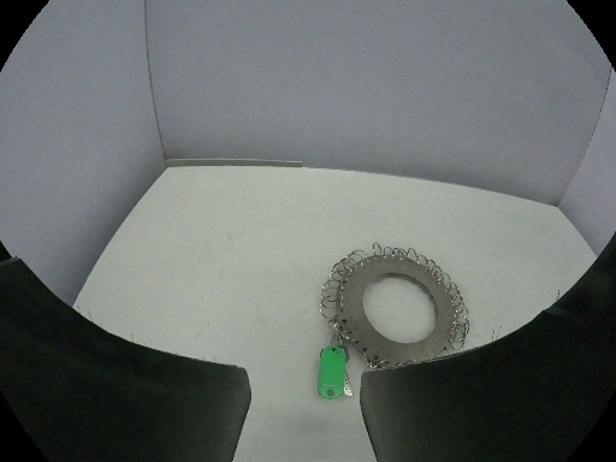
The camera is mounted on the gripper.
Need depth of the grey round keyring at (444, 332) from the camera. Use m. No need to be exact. Approx. 0.20 metres
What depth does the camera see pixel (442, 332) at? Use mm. Approx. 200 millimetres
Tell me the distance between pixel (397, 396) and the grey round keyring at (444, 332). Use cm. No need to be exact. Approx. 21 centimetres
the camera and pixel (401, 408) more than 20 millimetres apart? Yes
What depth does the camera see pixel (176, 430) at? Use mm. Approx. 26 millimetres
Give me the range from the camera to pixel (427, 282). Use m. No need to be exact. Approx. 0.25 metres
